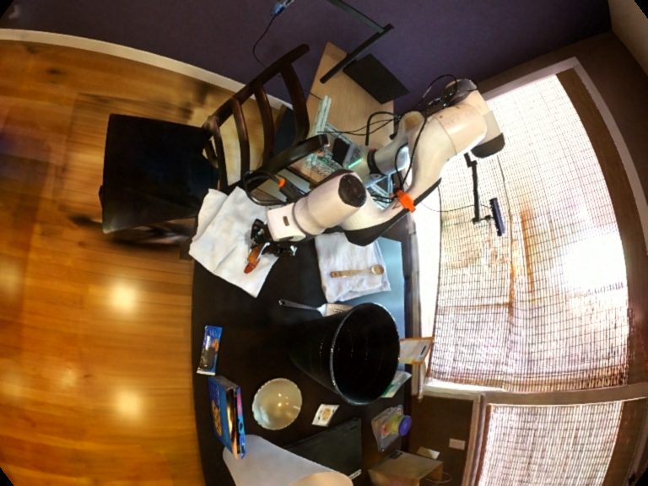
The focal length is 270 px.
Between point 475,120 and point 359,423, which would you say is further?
point 359,423

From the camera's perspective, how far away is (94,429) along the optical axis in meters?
0.784

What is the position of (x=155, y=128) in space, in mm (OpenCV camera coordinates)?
(-713, -484, 926)

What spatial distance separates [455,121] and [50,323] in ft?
5.719

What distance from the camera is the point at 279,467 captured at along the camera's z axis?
1.519 ft

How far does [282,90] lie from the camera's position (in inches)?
70.09

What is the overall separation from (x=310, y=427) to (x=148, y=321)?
94.9 centimetres

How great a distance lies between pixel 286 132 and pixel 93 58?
60.27 inches

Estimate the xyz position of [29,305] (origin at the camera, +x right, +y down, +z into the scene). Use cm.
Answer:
(-142.6, 30.4, 72.3)

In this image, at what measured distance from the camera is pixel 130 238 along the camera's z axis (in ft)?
3.812

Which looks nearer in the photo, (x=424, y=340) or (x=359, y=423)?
(x=359, y=423)

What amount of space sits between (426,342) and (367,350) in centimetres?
38.9

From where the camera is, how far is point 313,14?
1.153 m

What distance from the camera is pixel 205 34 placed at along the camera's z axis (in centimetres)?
120.0

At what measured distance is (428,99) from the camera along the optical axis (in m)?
1.823

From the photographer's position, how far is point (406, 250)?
194.0cm

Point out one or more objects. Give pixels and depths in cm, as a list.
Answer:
- brown box (394,470): 83.1 cm
- white cloth (343,255): 103.1 cm
- blue snack bar box (226,417): 52.1 cm
- black bin (323,348): 62.3 cm
- metal turner (331,310): 94.1 cm
- black chair (139,181): 86.3 cm

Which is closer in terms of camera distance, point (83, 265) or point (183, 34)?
point (83, 265)
